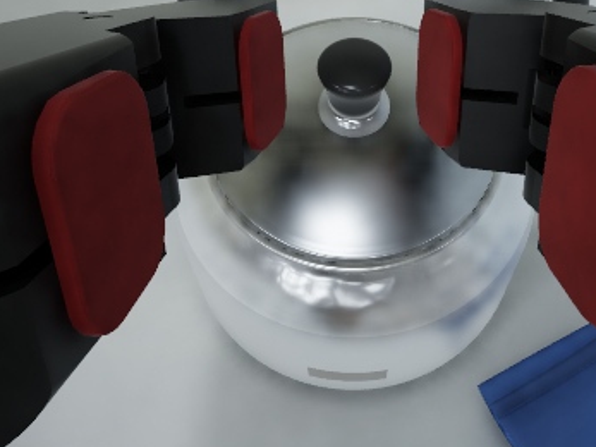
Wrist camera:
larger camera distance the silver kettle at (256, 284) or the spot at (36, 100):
The silver kettle at (256, 284).
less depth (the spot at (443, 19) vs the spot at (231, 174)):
The spot at (443, 19).
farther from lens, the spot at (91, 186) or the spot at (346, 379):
The spot at (346, 379).
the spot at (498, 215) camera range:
18.4 centimeters.
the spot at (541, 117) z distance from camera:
10.6 centimeters.
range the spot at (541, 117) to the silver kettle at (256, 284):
11.3 centimeters.
